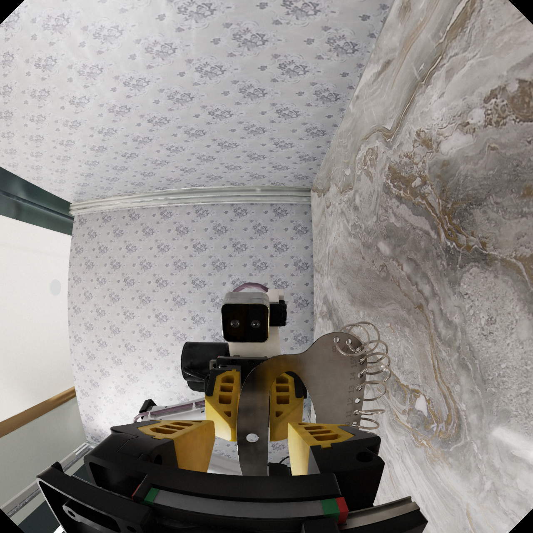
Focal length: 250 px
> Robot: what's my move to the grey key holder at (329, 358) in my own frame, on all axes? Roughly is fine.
Right: 5 centimetres; up: 4 centimetres; forward: 2 centimetres
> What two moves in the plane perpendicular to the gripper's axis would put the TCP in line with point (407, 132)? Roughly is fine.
Right: 15 centimetres; up: 23 centimetres
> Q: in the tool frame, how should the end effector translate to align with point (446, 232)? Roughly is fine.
Right: 15 centimetres; up: 12 centimetres
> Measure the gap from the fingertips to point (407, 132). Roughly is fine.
Approximately 28 centimetres
